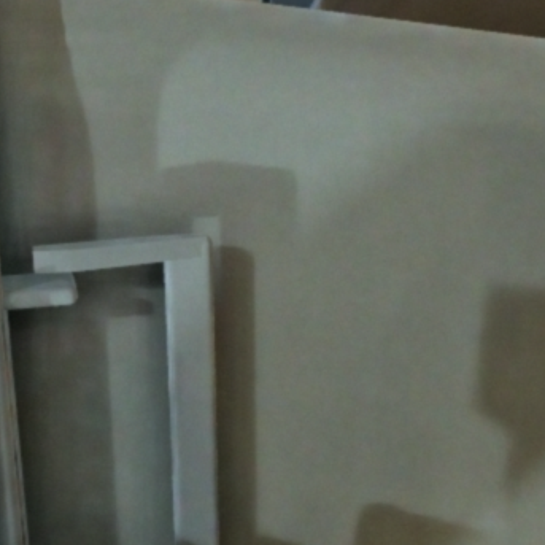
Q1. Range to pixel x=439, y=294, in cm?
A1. 11.9 cm.

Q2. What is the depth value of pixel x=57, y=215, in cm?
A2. About 8.6 cm from the camera.

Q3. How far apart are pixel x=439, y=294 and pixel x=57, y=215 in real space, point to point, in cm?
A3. Around 7.2 cm, point to point.

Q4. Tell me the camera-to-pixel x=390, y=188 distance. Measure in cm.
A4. Depth: 10.9 cm.

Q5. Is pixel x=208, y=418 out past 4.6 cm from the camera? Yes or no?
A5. yes

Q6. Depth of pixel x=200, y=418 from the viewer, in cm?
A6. 9.2 cm or so.

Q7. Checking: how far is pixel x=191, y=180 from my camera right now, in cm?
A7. Pixel x=191, y=180 sits about 9.4 cm away.

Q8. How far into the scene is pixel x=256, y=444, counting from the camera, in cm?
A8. Depth: 10.8 cm.

